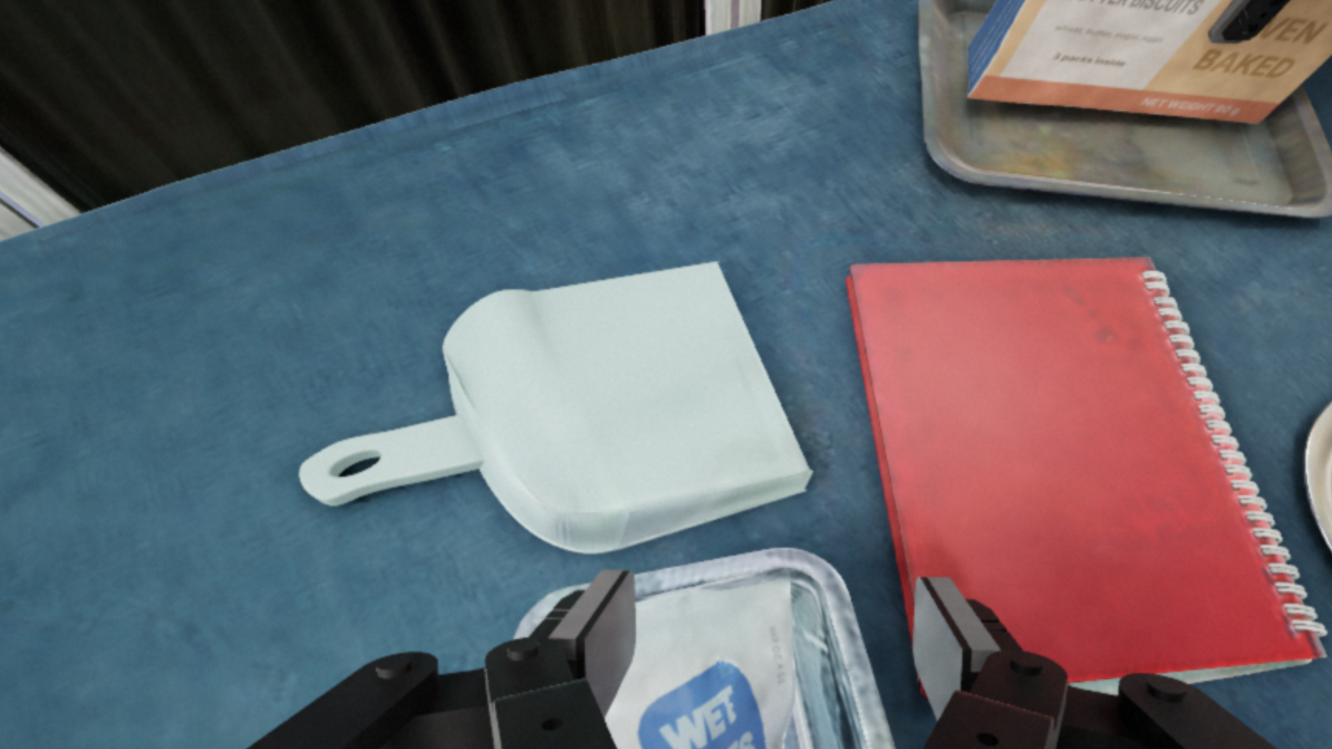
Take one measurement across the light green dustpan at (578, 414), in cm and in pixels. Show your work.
Real size ≈ 19.8 cm
Endpoints: (314, 497), (759, 358)
Apparent size = √((759 − 314)² + (497 − 358)²) = 466 px
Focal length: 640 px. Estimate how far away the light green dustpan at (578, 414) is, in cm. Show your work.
Distance from the camera = focal length × real size ÷ apparent size = 640 × 19.8 ÷ 466 = 27.2 cm
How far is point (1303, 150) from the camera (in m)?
0.403
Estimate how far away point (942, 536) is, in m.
0.276
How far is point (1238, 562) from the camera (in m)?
0.284
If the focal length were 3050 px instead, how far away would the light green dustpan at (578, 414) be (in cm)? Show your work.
Distance from the camera = focal length × real size ÷ apparent size = 3050 × 19.8 ÷ 466 = 129.6 cm
